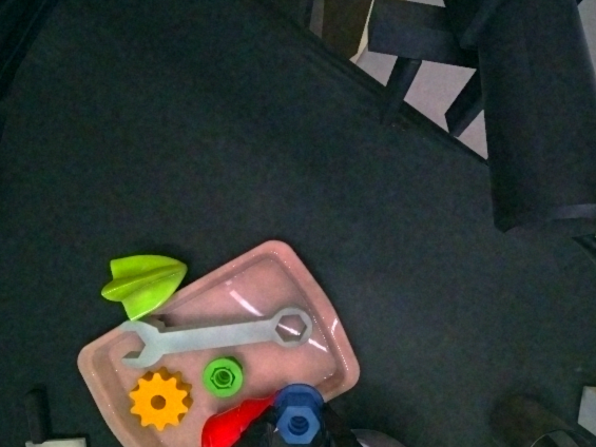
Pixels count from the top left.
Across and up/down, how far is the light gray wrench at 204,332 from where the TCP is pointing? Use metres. To point right at the light gray wrench at 204,332, I need to shift 0.081 metres left and 0.038 metres up.
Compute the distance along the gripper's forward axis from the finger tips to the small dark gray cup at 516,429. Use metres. Only counting the approach direction, the small dark gray cup at 516,429 is forward of the fingertip plane by 0.039 metres.
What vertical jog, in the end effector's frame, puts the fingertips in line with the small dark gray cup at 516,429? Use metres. The up/down move of the end effector in its own frame that lines it up with the small dark gray cup at 516,429 is 0.043 metres down.
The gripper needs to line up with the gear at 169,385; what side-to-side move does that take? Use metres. Lining my fingers up with the gear at 169,385 takes a sideways move of 0.116 metres left.
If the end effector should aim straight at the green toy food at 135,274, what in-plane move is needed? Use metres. The lateral and vertical move bringing the gripper in line with the green toy food at 135,274 is 0.130 metres left and 0.088 metres up.
